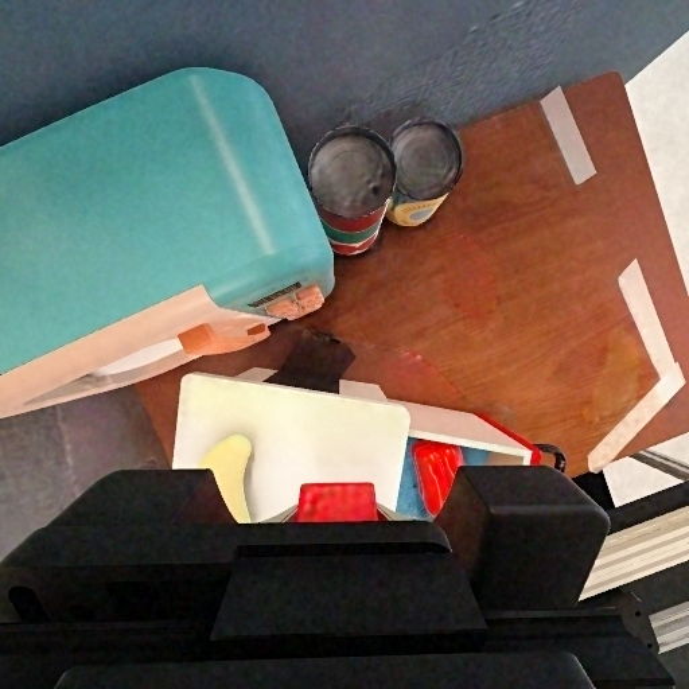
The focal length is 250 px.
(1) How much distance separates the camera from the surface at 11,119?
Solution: 0.121 meters
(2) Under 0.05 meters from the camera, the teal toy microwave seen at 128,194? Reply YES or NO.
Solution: NO
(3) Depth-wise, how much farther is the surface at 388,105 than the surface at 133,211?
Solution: 0.089 meters
